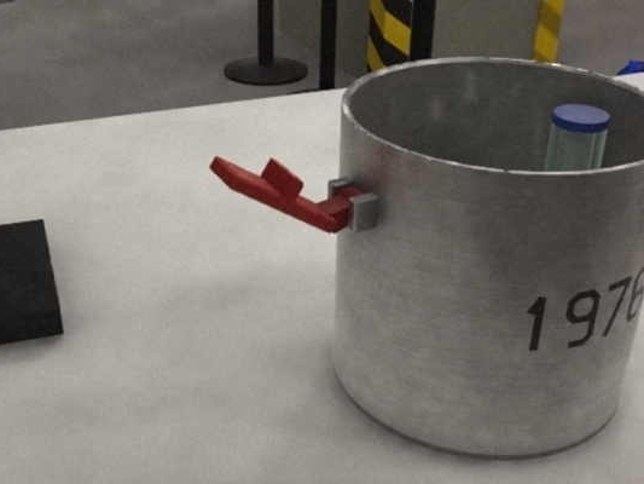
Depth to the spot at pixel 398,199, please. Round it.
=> Around 38 cm
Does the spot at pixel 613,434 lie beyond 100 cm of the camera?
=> No
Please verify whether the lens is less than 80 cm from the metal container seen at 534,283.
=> Yes
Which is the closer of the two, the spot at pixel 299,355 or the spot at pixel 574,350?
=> The spot at pixel 574,350
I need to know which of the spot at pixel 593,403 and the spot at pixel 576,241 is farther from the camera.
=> The spot at pixel 593,403
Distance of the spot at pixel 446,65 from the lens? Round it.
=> Around 49 cm
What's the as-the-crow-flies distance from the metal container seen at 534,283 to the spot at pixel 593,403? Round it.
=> Around 9 cm
